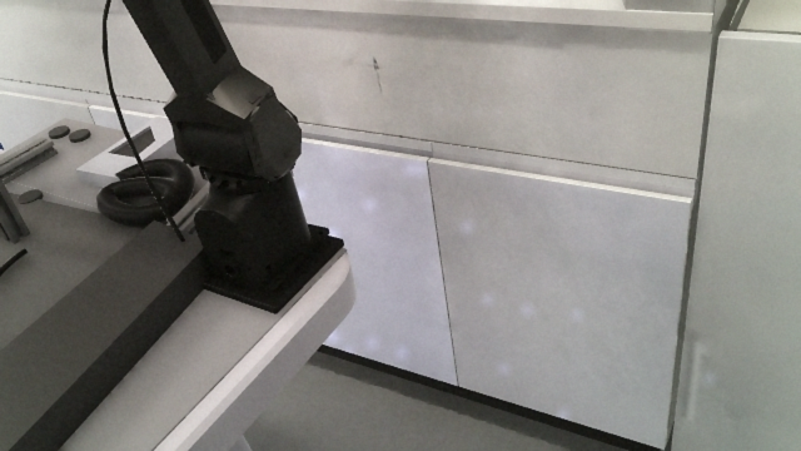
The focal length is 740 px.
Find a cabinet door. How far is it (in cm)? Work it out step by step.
Location: (582, 322)
Endpoints: (445, 288), (678, 323)
Size in pixels = sqrt((678 - 445)^2 + (323 - 288)^2) = 236 px
True size ≈ 37.1 cm
Distance from the camera = focal length * true size / size in pixels = 740 * 37.1 / 236 = 116.3 cm
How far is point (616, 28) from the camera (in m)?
0.862
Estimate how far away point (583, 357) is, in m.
1.186
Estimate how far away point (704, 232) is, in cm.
96.2
